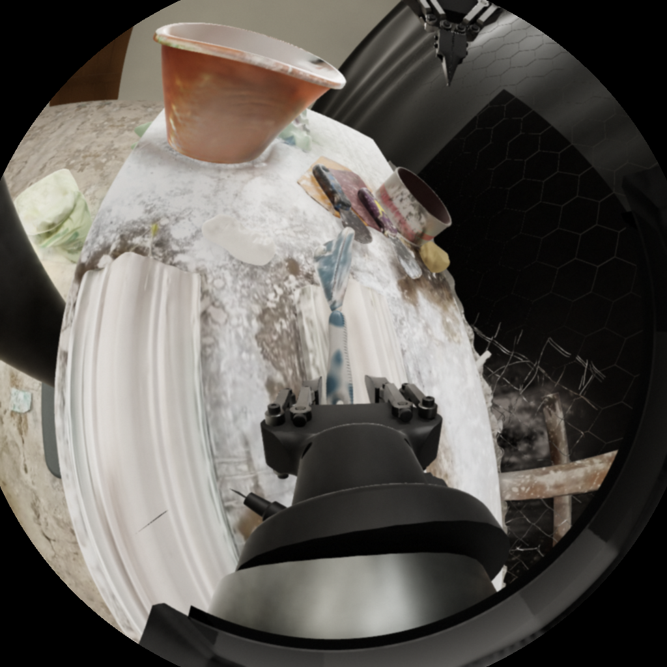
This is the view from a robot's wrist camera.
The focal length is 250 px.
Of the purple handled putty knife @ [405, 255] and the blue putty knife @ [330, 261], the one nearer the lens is the blue putty knife.
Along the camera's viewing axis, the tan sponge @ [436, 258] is 46 cm out.
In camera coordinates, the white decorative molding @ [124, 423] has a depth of 12 cm.
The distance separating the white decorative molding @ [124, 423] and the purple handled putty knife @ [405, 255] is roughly 46 cm.
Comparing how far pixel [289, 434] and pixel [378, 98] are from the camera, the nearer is pixel [289, 434].
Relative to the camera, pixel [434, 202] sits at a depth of 53 cm.
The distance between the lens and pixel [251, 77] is 16 cm.
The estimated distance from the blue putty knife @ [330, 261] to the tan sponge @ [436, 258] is 28 cm.
